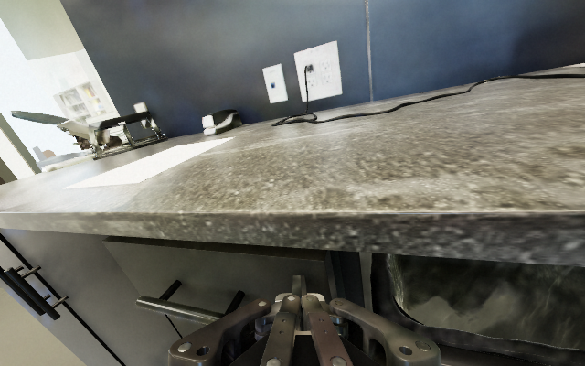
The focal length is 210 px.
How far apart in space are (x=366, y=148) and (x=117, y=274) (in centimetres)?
43.6

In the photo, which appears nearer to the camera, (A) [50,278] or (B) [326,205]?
(B) [326,205]

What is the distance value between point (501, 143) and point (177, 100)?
1018 millimetres

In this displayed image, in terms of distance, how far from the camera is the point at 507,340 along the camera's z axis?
8.62 inches

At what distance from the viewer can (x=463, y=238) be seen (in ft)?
0.397

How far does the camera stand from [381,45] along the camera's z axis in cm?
58.9

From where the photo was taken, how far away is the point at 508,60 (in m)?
0.524

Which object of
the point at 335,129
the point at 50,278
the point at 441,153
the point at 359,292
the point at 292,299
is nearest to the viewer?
the point at 292,299

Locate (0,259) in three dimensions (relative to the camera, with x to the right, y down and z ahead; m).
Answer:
(-0.731, 0.191, 0.518)

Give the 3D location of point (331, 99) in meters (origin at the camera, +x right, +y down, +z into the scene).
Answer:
(0.130, -0.280, 0.692)

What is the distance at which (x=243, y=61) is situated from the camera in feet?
2.382

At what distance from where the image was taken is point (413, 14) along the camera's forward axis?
0.540m

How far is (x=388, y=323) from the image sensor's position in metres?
0.112

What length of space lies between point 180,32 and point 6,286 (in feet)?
3.282

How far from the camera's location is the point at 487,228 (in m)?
0.115

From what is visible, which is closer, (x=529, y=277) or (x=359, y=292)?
(x=359, y=292)

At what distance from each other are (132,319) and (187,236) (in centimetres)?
38.5
